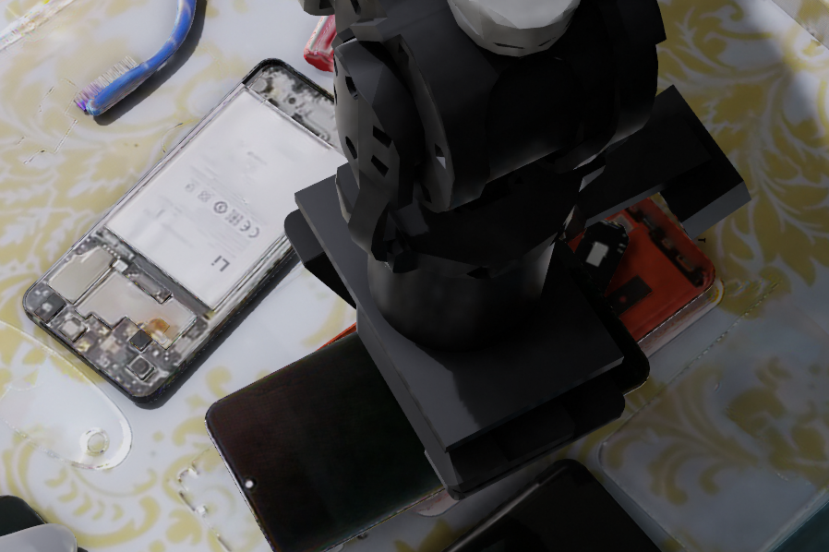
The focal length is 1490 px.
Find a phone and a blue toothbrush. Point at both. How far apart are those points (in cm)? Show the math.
Phone: at (265, 138), depth ~ 65.8 cm
Blue toothbrush: at (115, 82), depth ~ 66.7 cm
Offset in the image plane ~ 7.2 cm
Depth offset = 66.7 - 65.8 = 0.9 cm
Distance = sqrt(offset in the image plane**2 + depth offset**2) = sqrt(7.2**2 + 0.9**2) = 7.3 cm
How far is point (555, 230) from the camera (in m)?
0.416
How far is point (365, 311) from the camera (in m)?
0.478
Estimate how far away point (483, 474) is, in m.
0.477
